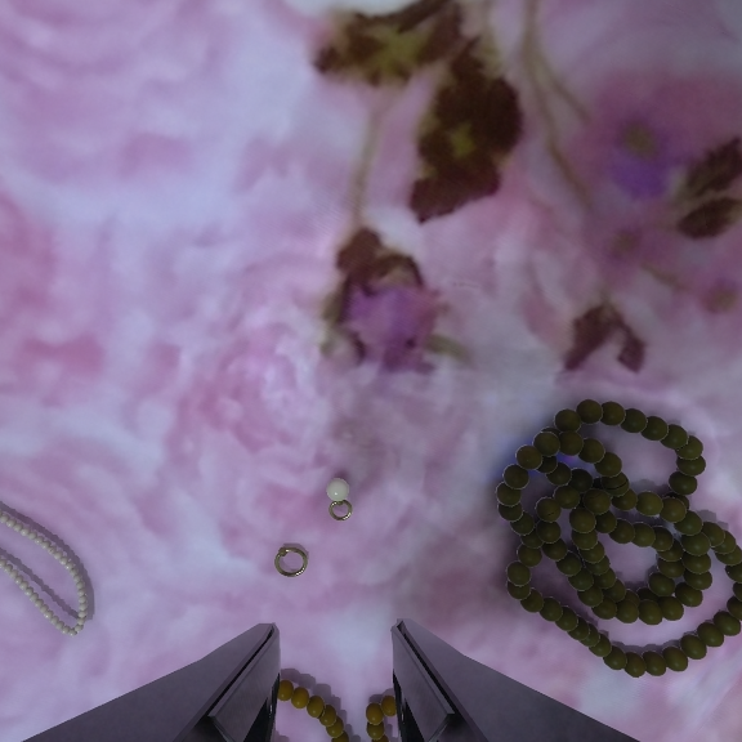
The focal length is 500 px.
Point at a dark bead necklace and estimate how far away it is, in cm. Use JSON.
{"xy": [685, 562], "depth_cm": 17.5}
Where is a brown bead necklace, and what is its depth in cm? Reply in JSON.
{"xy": [320, 711], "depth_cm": 19.6}
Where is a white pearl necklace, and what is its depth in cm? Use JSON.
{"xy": [44, 544], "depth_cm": 18.7}
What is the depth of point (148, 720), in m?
0.061
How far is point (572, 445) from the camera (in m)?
0.165
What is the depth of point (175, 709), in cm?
6.5
